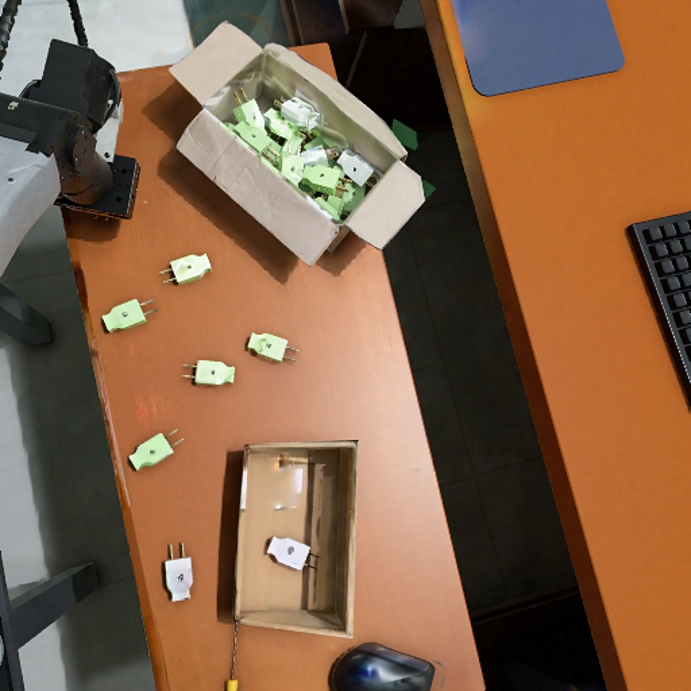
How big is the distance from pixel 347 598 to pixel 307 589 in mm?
105

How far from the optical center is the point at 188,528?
77.1 centimetres

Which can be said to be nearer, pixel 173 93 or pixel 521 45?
pixel 521 45

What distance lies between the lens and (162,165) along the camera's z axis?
0.85 metres

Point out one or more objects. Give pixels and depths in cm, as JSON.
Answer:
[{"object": "green plug", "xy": [184, 271], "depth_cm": 80.8}, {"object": "open box", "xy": [305, 510], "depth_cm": 77.9}]

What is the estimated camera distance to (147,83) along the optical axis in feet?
2.83

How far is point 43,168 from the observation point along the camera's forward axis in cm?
52.7

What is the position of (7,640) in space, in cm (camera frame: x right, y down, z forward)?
(-35.8, 31.3, 70.8)

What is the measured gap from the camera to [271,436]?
80.4 centimetres

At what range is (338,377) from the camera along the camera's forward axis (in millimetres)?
829

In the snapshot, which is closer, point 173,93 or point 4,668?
point 4,668

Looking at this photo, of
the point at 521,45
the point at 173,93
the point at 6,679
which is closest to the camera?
the point at 6,679

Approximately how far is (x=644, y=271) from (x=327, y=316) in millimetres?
368

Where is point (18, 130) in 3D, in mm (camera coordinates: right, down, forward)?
(-260, -171, 532)

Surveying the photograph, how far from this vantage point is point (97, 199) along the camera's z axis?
2.356 ft

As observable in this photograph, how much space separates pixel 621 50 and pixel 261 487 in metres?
0.66

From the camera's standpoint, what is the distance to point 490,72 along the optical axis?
2.424ft

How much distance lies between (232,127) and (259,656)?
0.63m
